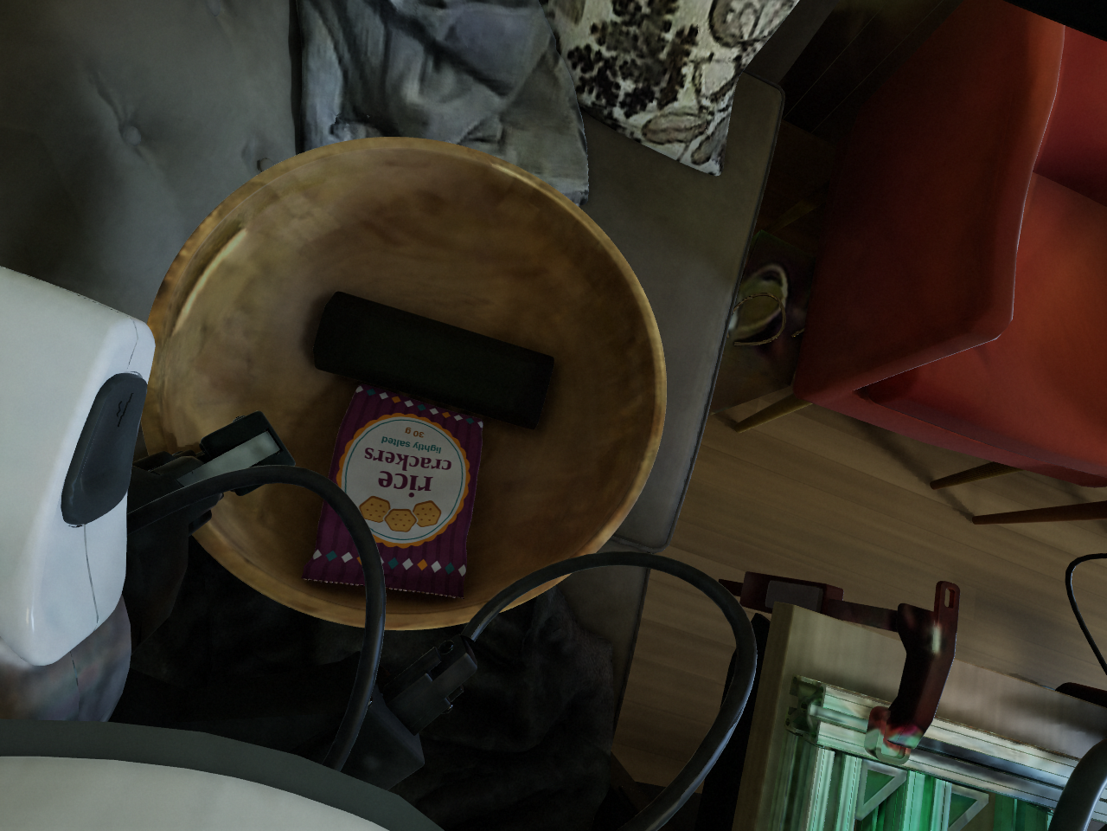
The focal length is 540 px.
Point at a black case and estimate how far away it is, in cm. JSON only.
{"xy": [379, 358], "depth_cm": 36.4}
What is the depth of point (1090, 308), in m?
0.936
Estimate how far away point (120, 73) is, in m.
0.447
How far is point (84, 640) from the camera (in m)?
0.111
